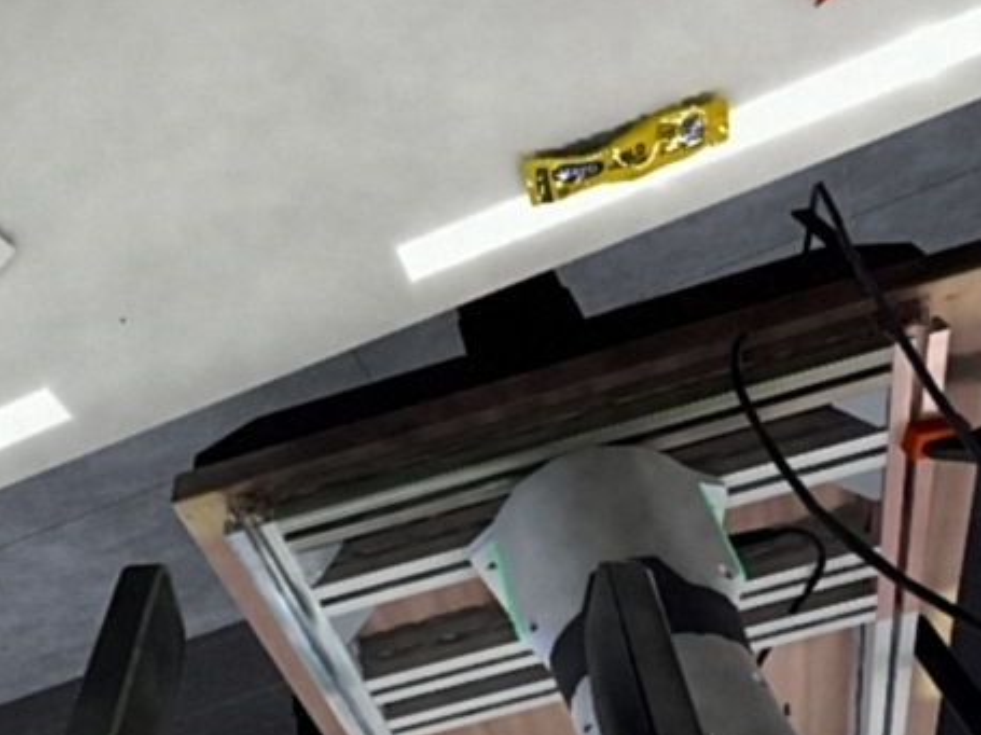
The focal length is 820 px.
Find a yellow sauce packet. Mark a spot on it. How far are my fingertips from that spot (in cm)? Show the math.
Where the fingertips would meet: at (389, 568), depth ≈ 13.5 cm
Yellow sauce packet: at (656, 136), depth ≈ 41.9 cm
Ahead = object depth - fingertip depth = 41.9 - 13.5 = 28.4 cm
Right of the fingertips ≈ 13.6 cm
Down from the fingertips ≈ -14.0 cm
Straight-line distance = √(ahead² + right² + down²) = √(28.4² + 13.6² + (-14.0)²) = 34.5 cm
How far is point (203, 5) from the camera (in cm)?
37.1
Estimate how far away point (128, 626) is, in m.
0.112
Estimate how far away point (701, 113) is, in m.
0.415
